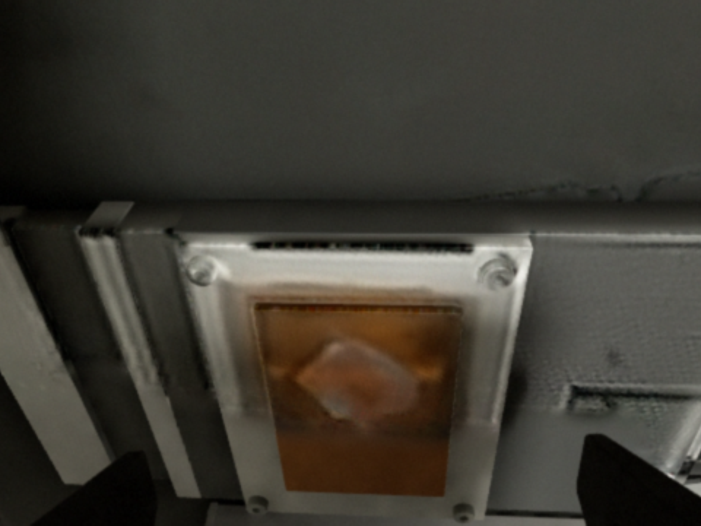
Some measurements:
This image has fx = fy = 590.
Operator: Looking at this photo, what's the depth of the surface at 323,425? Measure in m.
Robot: 0.131 m
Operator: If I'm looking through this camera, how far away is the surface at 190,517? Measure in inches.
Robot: 7.5 in
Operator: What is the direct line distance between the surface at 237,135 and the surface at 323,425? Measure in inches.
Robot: 2.6 in
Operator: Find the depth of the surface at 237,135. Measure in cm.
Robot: 10.9 cm
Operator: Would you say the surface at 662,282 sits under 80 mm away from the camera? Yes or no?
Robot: No
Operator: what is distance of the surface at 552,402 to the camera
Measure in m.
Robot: 0.129 m
